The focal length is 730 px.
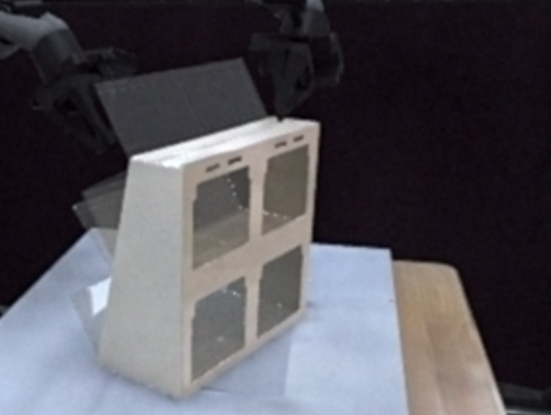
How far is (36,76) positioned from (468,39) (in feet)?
3.894

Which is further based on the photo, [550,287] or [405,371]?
[550,287]

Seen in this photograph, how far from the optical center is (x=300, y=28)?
910 mm

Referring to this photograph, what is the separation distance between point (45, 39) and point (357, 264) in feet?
1.882

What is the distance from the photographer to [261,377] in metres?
0.809

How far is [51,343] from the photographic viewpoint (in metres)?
0.846

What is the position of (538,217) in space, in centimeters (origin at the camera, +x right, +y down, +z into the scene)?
(66.8, 3.2, 207.1)

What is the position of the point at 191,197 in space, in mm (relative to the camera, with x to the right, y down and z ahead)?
(-80, -9, 696)

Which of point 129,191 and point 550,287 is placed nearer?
point 129,191

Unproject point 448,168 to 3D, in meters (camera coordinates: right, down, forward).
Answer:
(0.449, -0.099, 2.091)

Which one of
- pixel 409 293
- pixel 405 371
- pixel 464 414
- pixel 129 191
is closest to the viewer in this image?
pixel 129 191

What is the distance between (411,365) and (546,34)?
130.6 cm

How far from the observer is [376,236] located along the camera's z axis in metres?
2.166

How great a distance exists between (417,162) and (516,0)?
0.497 metres

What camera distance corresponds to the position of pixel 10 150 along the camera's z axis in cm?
222.9

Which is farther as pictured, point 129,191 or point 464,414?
point 464,414

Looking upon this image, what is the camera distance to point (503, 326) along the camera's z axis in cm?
216.3

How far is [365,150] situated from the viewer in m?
2.110

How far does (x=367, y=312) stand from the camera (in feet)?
3.239

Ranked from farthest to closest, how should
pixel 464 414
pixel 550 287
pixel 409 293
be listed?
pixel 550 287
pixel 409 293
pixel 464 414

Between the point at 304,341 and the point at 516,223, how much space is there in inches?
52.24

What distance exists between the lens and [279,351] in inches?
34.17

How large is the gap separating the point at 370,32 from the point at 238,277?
1348 mm
